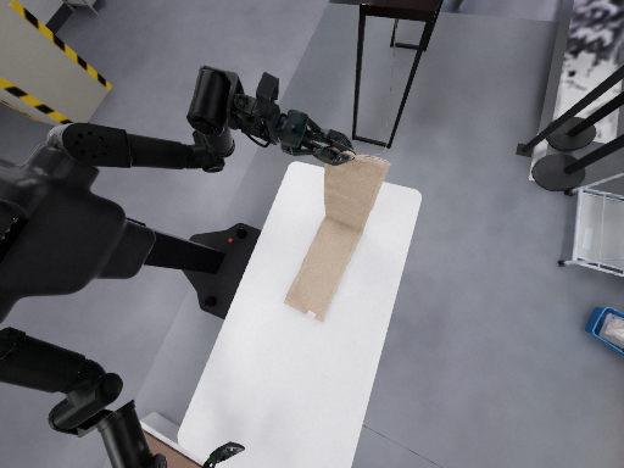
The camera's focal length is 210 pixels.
Q: Which of the rack at pixel (596, 213) and the brown towel at pixel (316, 285) is at the greater distance from the camera?
A: the rack
Q: Has the blue bin at pixel (594, 326) got more than 80 centimeters of space between it and the camera? Answer yes or no.
A: yes
Q: Could you estimate how far the post at pixel (567, 171) is from the camera?
A: 149 centimeters
Q: Give me the range from the camera to the point at (282, 463).
A: 70 centimeters
Q: Would you say the point at (182, 159) sits under 100 centimeters away from the camera? Answer yes or no.
A: yes
Q: Between the brown towel at pixel (316, 285) and the post at pixel (567, 171), what's the distance?
A: 201 centimeters
Q: From the viewpoint of this shot, is the point at (446, 405) under 50 centimeters away? Answer yes or no.
A: no
